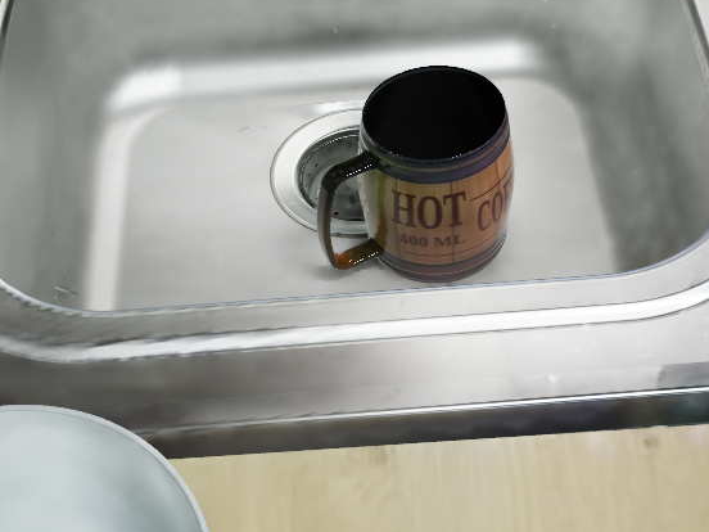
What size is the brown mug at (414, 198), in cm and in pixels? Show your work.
Actual size ~ 13.2 cm
Opposite edges: (402, 277), (435, 65)
Size in the image = sqrt((435 - 402)**2 + (277 - 65)**2) = 215 px
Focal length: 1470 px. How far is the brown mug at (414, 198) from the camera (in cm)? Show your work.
Distance from the camera = focal length * actual size / size in the image = 1470 * 13.2 / 215 = 90.3 cm
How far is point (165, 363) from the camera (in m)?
0.695
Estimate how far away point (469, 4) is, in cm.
103.3
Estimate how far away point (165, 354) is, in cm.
69.9
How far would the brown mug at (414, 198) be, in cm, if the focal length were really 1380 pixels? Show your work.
Distance from the camera = focal length * actual size / size in the image = 1380 * 13.2 / 215 = 84.7 cm
